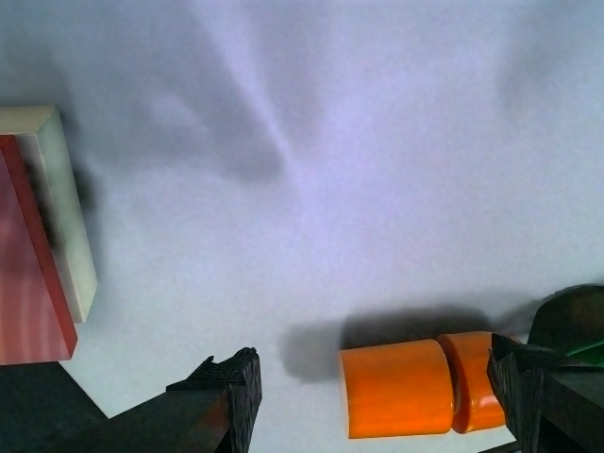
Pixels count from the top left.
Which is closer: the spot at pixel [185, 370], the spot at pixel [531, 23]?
the spot at pixel [531, 23]
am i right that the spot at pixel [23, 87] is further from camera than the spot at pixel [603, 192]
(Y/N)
N
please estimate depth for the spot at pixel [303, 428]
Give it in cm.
about 26.9 cm
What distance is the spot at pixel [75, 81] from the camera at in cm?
about 17.0 cm
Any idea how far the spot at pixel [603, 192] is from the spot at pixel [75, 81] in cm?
about 19.1 cm
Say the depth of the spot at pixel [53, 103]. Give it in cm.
about 17.3 cm
